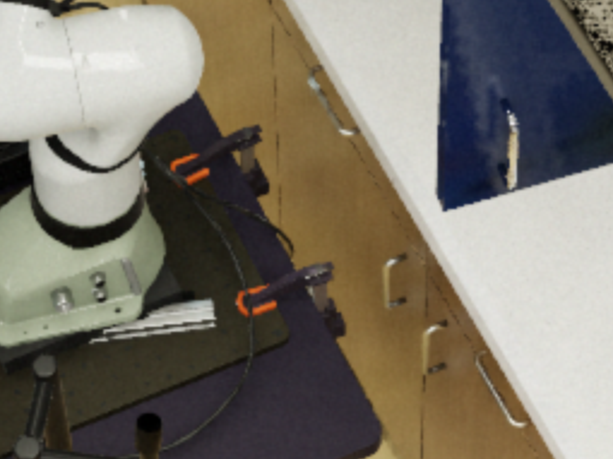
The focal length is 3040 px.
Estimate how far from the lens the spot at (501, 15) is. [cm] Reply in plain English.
Close to 249 centimetres.
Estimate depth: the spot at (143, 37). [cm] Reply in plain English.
295 centimetres or so.
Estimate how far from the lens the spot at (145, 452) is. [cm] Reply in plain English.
274 centimetres or so.
